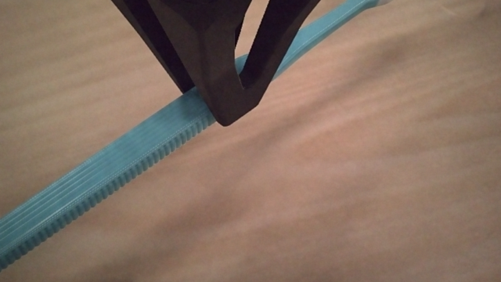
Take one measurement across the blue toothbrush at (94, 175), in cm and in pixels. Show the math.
True size ≈ 1.2 cm
Endpoints: (84, 160), (109, 195)
Size in the image = sqrt((109 - 84)^2 + (195 - 160)^2) = 43 px
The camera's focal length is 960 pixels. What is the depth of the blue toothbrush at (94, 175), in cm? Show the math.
Distance from the camera = focal length * true size / size in the image = 960 * 1.2 / 43 = 26.8 cm
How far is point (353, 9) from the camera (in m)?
0.310
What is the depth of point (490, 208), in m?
0.297
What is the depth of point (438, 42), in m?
0.346
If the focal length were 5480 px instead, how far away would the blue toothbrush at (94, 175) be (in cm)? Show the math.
Distance from the camera = focal length * true size / size in the image = 5480 * 1.2 / 43 = 152.9 cm
